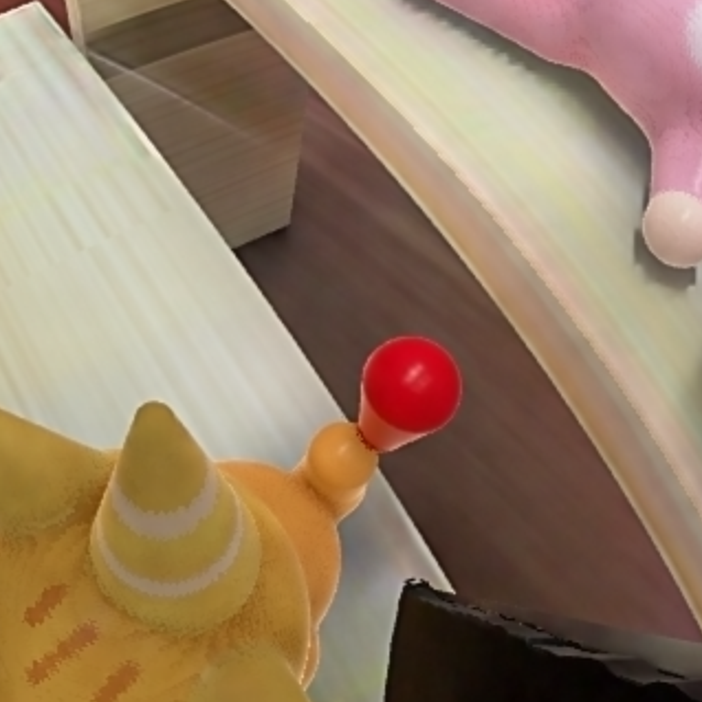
Q1. Give me the range from the camera to the surface at (381, 540).
A1. approx. 0.114 m

Q2. Can you tell how far the surface at (505, 49) is from the camera?
A2. approx. 0.082 m

Q3. Depth of the surface at (326, 137) from the viewer?
A3. approx. 0.299 m

Q4. The surface at (505, 84) vs the surface at (304, 434), which is nearer the lens?
A4. the surface at (505, 84)

Q5. quick q: the surface at (467, 9) farther from cam than the surface at (38, 67)? Yes or no?
A5. no

